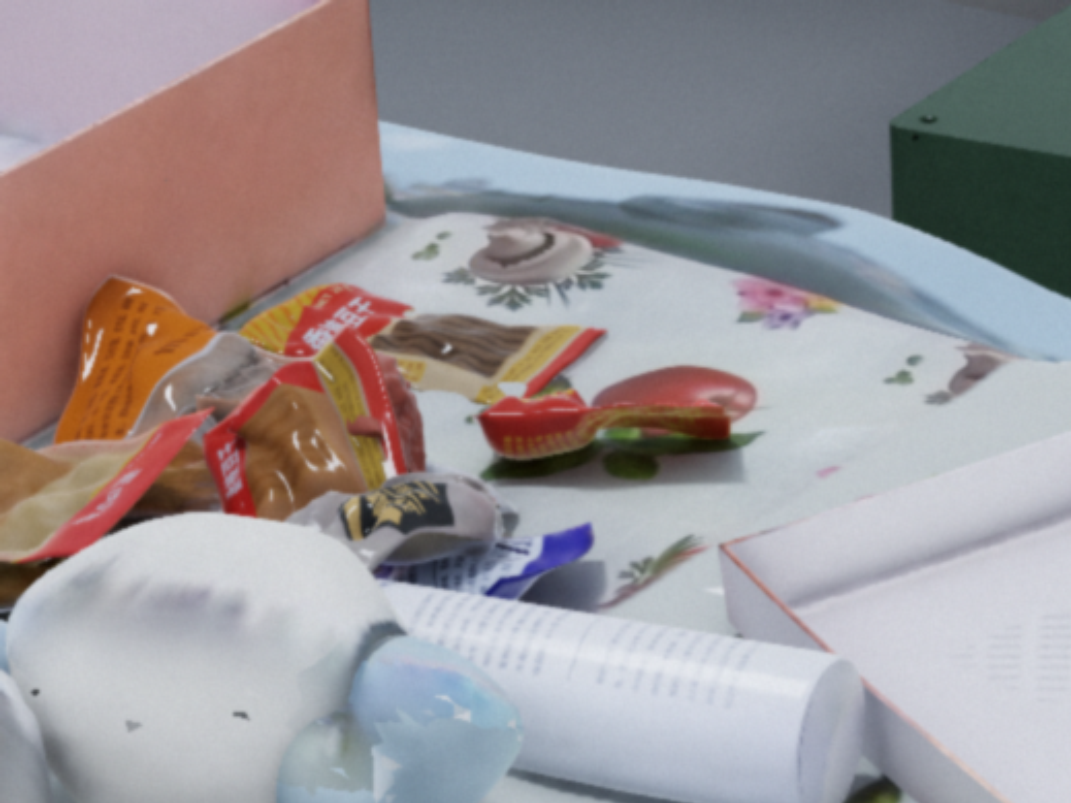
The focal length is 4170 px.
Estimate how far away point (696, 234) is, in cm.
177.3
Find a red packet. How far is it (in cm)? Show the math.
Position in the image: (543, 415)
Endpoints: (481, 430), (722, 406)
Apparent span = √((722 − 481)² + (430 − 406)²) = 242 px
Actual span ≈ 9.2 cm
Distance from the camera = focal length × actual span / apparent span = 4170 × 9.2 / 242 = 158.5 cm
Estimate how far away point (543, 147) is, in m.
3.270
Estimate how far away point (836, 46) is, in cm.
345.4
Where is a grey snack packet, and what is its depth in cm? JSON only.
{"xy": [417, 535], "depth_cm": 144.9}
